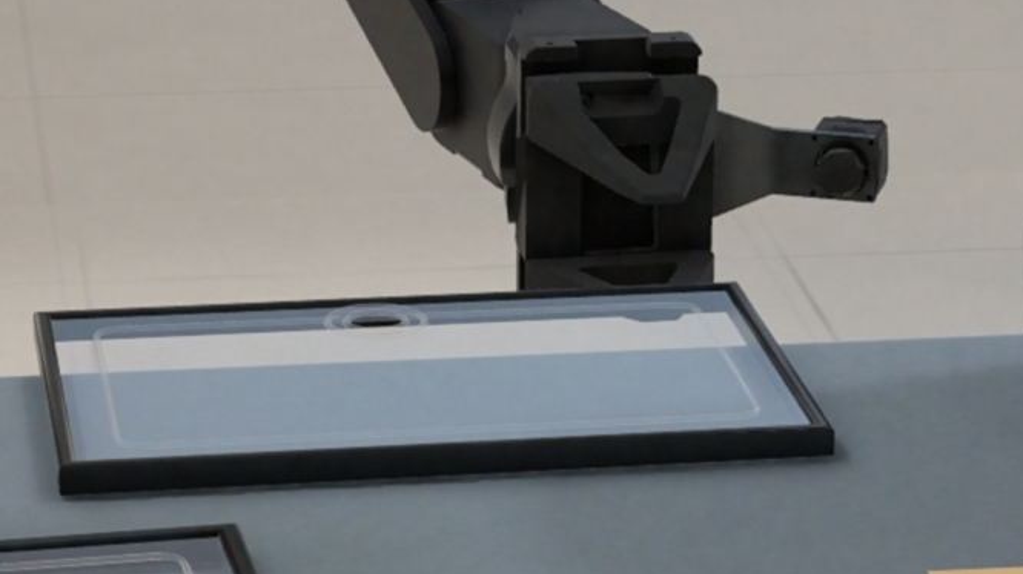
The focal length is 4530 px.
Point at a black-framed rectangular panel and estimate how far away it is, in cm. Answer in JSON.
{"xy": [241, 401], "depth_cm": 140.8}
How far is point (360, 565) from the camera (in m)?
1.30
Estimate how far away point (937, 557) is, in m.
1.31
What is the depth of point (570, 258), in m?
1.61
